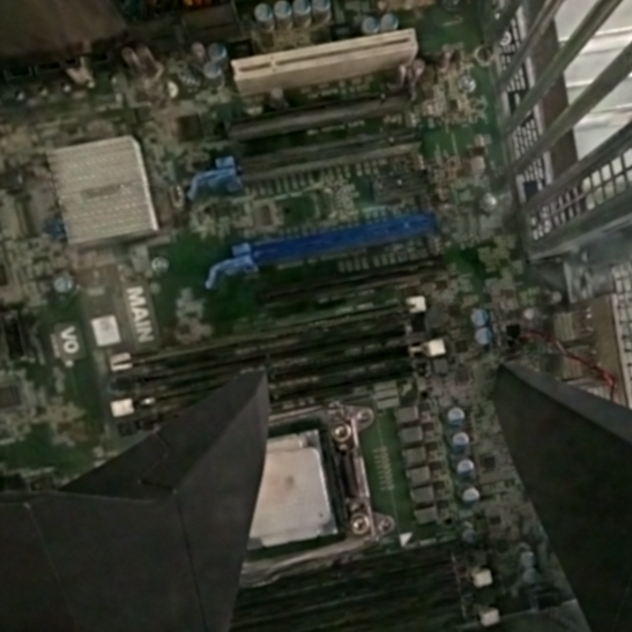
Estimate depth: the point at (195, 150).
Roughly 25.7 centimetres.

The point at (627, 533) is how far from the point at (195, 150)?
Roughly 24.3 centimetres.

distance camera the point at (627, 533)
Roughly 6.3 centimetres.

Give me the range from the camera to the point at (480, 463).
Roughly 23.9 centimetres.

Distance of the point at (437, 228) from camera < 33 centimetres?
Yes.

